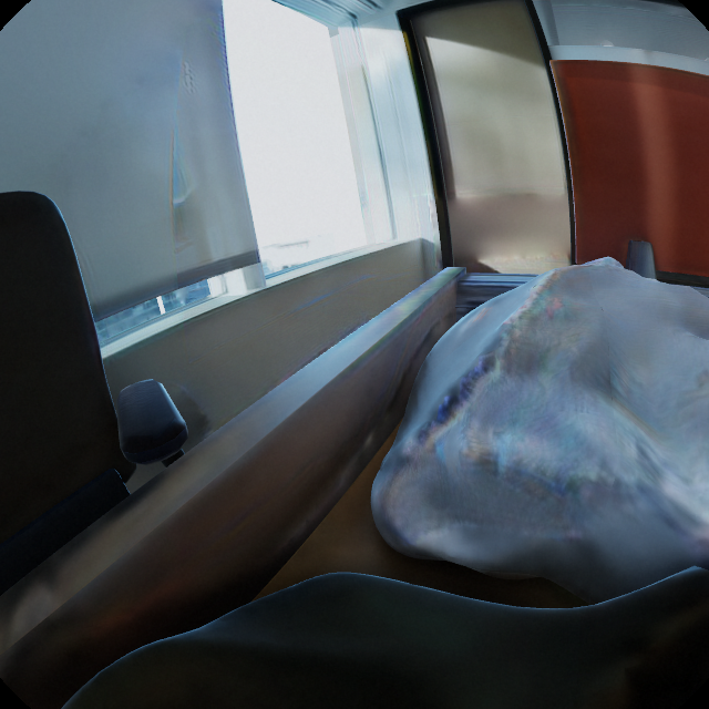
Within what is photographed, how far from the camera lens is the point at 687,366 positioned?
0.09m

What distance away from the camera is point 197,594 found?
0.12 m

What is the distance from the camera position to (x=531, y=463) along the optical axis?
4.81 inches

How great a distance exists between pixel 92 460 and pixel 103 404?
8.4 cm

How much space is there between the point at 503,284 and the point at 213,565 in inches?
18.00

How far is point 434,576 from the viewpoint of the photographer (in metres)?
0.14

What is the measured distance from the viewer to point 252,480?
15.5cm

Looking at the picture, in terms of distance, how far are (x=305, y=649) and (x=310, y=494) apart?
0.13 meters

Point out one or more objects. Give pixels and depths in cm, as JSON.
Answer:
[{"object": "crumpled white cloth", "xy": [532, 503], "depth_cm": 11.3}]

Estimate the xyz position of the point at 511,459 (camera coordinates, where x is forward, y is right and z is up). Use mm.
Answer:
(132, 71, -47)

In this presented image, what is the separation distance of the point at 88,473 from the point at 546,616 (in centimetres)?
52.2

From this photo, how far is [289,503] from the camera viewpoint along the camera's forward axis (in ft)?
0.59

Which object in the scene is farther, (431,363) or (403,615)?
(431,363)

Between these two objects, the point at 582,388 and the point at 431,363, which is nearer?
the point at 582,388

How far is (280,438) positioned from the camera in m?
0.17

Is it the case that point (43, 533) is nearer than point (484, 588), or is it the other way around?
point (484, 588)

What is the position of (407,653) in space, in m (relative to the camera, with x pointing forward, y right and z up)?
(0.065, 0.015, -0.084)

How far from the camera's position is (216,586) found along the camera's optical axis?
0.13 m
